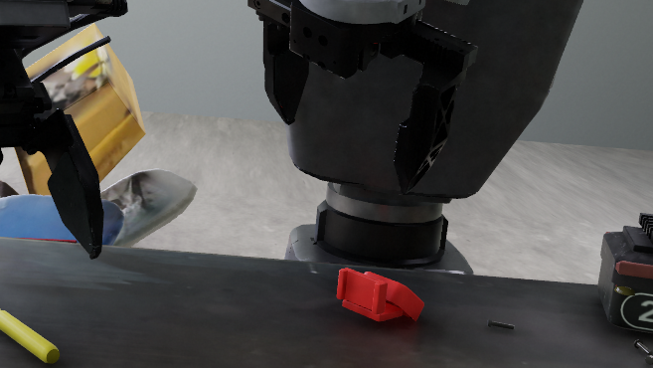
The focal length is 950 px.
How distant is the yellow screwdriver at (14, 332) from the red latch button at (364, 298)? About 17.7 centimeters.
I'm curious how long the red latch button at (364, 298) is. About 4.7 centimeters.
